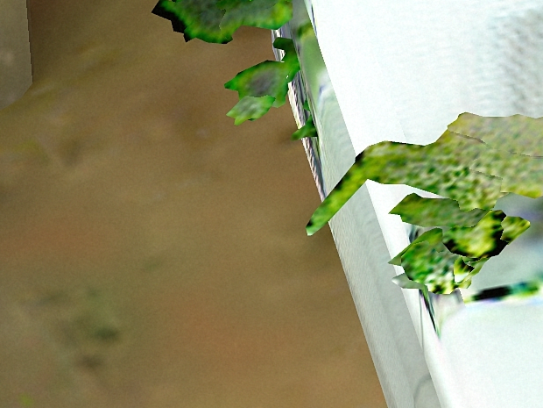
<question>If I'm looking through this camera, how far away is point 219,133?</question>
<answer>83.3 inches.</answer>
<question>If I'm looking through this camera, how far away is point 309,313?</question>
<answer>77.9 inches.</answer>
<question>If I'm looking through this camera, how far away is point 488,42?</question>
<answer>32.0 inches.</answer>
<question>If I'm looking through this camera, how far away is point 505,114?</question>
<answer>31.2 inches.</answer>
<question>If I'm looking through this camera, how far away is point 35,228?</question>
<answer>81.5 inches.</answer>
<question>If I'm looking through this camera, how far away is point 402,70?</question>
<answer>31.8 inches.</answer>
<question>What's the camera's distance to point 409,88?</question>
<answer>31.6 inches.</answer>
